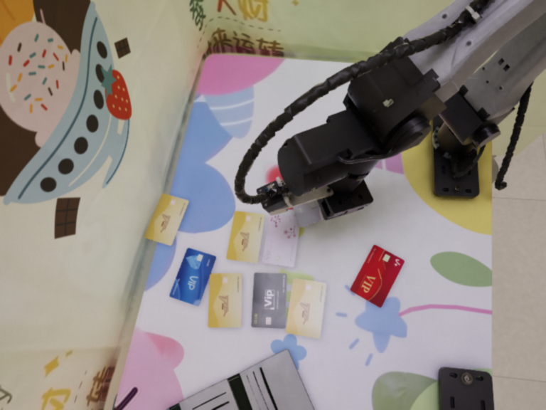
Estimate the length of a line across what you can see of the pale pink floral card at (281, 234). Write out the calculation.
Real size ≈ 8.4 cm
Edges: (277, 264), (284, 215)
Size in pixels = √((284 − 277)² + (264 − 215)²) = 49 px
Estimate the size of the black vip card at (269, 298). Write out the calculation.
Real size ≈ 8.5 cm
Edges: (268, 328), (270, 273)
Size in pixels = √((270 − 268)² + (328 − 273)²) = 55 px
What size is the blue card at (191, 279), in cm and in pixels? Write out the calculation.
Real size ≈ 8.6 cm
Edges: (183, 301), (201, 252)
Size in pixels = √((201 − 183)² + (301 − 252)²) = 52 px
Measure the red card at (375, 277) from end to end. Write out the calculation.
Real size ≈ 8.5 cm
Edges: (365, 298), (389, 252)
Size in pixels = √((389 − 365)² + (298 − 252)²) = 52 px
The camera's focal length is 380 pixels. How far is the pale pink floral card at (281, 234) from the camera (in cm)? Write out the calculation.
Depth = focal length × real size / size in pixels = 380 × 8.4 / 49 = 65.1 cm
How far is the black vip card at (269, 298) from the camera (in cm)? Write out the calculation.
Depth = focal length × real size / size in pixels = 380 × 8.5 / 55 = 58.7 cm
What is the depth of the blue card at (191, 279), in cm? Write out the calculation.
Depth = focal length × real size / size in pixels = 380 × 8.6 / 52 = 62.8 cm
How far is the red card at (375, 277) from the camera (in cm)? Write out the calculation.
Depth = focal length × real size / size in pixels = 380 × 8.5 / 52 = 62.1 cm
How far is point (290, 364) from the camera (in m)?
0.573
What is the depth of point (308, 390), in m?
0.564
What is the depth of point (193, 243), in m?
0.651
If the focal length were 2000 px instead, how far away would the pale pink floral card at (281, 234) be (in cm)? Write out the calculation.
Depth = focal length × real size / size in pixels = 2000 × 8.4 / 49 = 342.9 cm
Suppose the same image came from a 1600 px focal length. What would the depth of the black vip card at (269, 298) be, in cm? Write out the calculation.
Depth = focal length × real size / size in pixels = 1600 × 8.5 / 55 = 247.3 cm
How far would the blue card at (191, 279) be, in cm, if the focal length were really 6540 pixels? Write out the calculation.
Depth = focal length × real size / size in pixels = 6540 × 8.6 / 52 = 1081.6 cm
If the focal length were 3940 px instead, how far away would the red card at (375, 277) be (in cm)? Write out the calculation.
Depth = focal length × real size / size in pixels = 3940 × 8.5 / 52 = 644.0 cm
